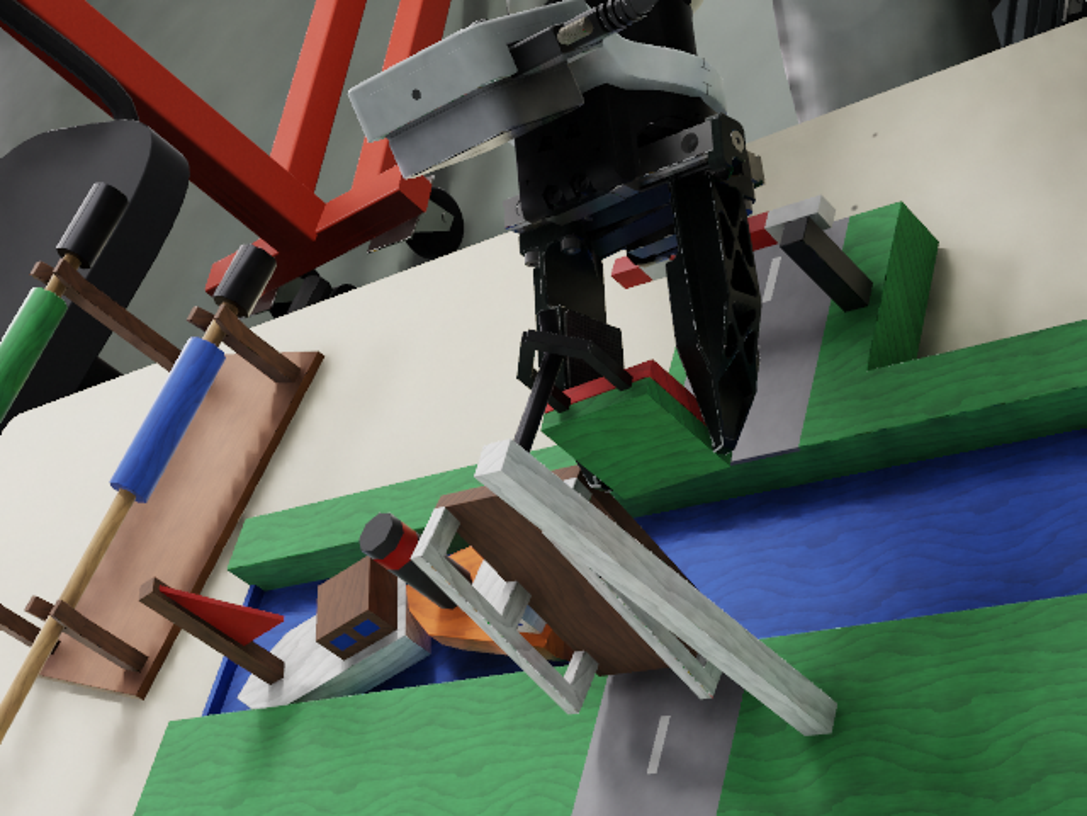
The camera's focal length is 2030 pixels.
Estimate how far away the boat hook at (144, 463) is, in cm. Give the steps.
True span ≈ 1.9 cm
Edge pixels: (125, 453), (162, 474)
Span in pixels = √((162 − 125)² + (474 − 453)²) = 43 px
Distance = focal length × true span / span in pixels = 2030 × 1.9 / 43 = 89.7 cm
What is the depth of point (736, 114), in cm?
232.1
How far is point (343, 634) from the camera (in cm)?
77.4
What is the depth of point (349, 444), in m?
0.920
